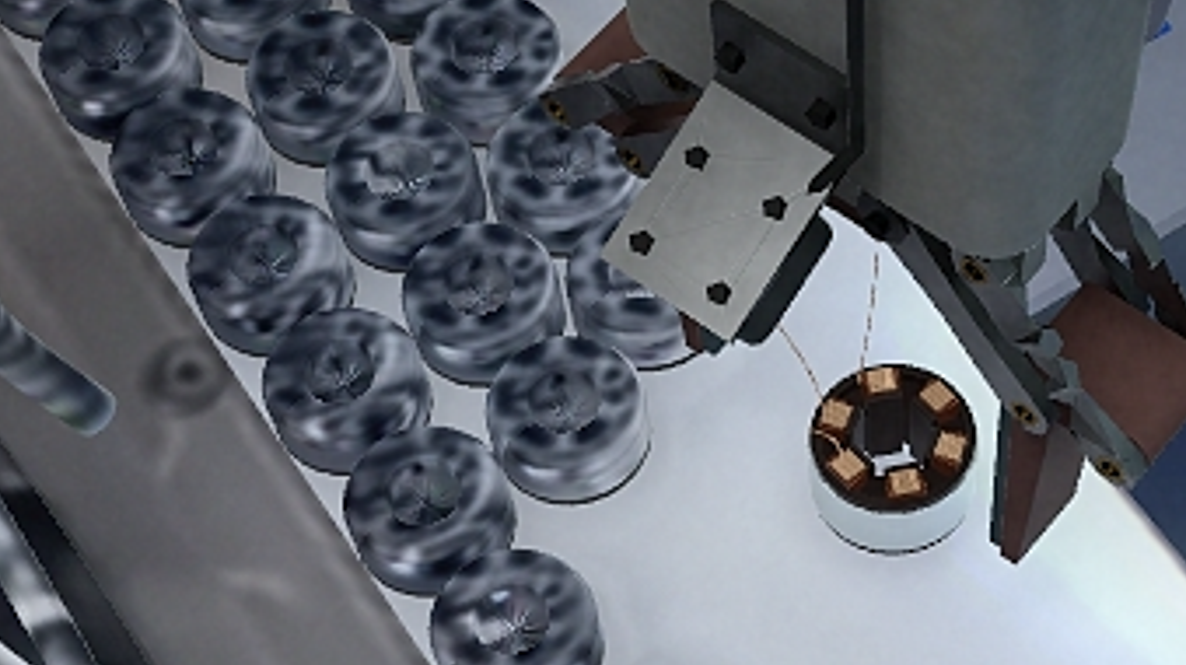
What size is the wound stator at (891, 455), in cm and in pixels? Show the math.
True size ≈ 4.0 cm
Edges: (878, 552), (905, 364)
Size in the image = √((905 - 878)² + (552 - 364)²) = 190 px
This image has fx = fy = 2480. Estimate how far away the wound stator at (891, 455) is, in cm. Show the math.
Depth = focal length · true size / size in the image = 2480 · 4.0 / 190 = 52.2 cm
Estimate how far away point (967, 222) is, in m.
0.388
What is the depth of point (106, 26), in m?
0.586
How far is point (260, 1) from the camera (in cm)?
58.3
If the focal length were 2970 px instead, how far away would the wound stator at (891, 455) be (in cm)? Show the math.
Depth = focal length · true size / size in the image = 2970 · 4.0 / 190 = 62.5 cm
